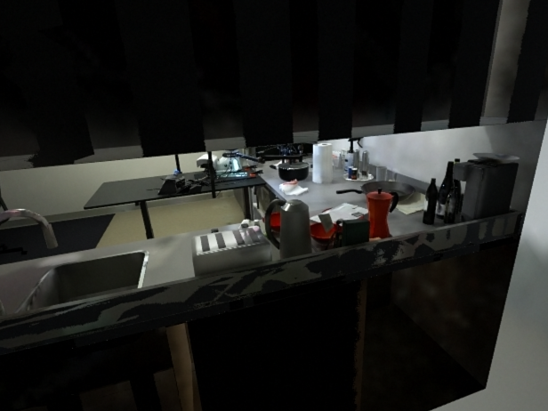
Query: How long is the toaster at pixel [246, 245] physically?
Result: 251 millimeters.
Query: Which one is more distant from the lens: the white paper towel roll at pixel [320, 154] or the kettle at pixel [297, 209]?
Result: The white paper towel roll.
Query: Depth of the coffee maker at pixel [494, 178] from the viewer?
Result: 1193 millimeters.
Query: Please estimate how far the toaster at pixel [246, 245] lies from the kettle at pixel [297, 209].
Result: 240 millimeters.
